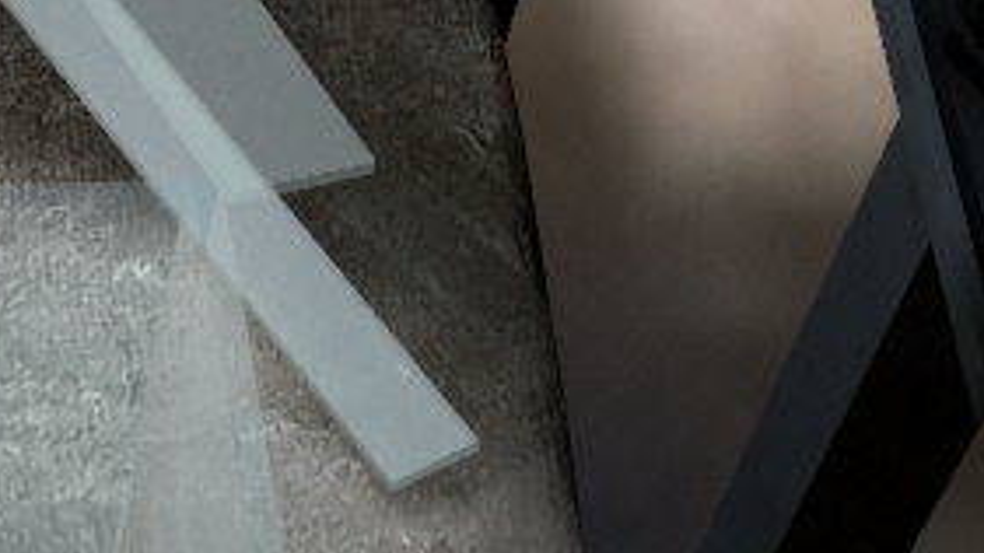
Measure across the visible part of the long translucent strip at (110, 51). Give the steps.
Real span ≈ 2.3 cm
Edges: (70, 84), (141, 28)
Span in the image = √((141 − 70)² + (84 − 28)²) = 90 px
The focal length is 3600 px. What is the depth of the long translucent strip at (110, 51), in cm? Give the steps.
Distance = focal length × real span / span in the image = 3600 × 2.3 / 90 = 92.0 cm
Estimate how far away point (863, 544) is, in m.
1.080
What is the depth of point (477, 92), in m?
0.895
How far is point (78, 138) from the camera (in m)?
0.874
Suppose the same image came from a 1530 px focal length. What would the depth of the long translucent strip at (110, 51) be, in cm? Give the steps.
Distance = focal length × real span / span in the image = 1530 × 2.3 / 90 = 39.1 cm
